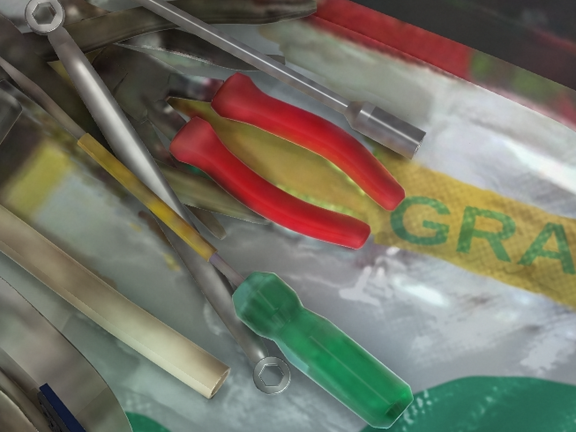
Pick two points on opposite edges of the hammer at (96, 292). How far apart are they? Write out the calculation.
Actual span ≈ 1.9 cm
Edge pixels: (83, 312), (104, 282)
Apparent span = √((104 - 83)² + (312 - 282)²) = 37 px
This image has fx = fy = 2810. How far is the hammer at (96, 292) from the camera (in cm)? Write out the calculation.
Depth = focal length × actual span / apparent span = 2810 × 1.9 / 37 = 144.3 cm
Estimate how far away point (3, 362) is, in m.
1.331
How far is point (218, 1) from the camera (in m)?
1.517
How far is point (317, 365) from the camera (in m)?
1.424
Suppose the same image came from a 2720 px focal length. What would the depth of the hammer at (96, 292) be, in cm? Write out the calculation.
Depth = focal length × actual span / apparent span = 2720 × 1.9 / 37 = 139.7 cm
